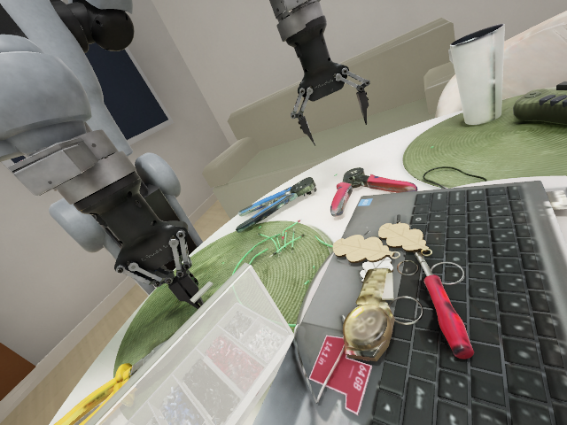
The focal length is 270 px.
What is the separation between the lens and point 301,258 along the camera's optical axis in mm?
432

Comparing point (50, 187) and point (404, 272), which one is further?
point (404, 272)

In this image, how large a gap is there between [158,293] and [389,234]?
45.2cm

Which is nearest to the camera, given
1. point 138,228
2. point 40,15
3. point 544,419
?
point 544,419

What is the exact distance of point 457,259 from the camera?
0.26m

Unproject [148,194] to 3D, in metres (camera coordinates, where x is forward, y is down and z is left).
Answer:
(0.675, -0.046, 0.342)

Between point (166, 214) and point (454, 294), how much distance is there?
2.206ft

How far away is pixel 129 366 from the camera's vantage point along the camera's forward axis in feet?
1.20

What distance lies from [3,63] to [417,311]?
40.0 centimetres

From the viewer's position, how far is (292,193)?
596mm

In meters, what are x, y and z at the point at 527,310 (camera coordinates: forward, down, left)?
(0.198, 0.073, -0.181)

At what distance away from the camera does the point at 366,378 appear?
202 millimetres

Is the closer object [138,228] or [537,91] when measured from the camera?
[138,228]

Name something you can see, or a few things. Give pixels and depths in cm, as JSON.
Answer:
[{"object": "blue wire stripper", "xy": [292, 193], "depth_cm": 59.6}, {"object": "gold wristwatch", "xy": [360, 334], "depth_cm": 21.8}, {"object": "wooden keychain", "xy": [357, 245], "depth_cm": 31.8}, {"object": "tall white cylinder", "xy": [485, 59], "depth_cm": 48.1}, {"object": "red screwdriver", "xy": [445, 312], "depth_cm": 20.5}]

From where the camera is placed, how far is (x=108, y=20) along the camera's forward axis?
1.959 feet

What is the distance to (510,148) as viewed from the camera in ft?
1.44

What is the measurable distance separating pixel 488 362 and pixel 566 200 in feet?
0.66

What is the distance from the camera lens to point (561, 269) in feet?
0.70
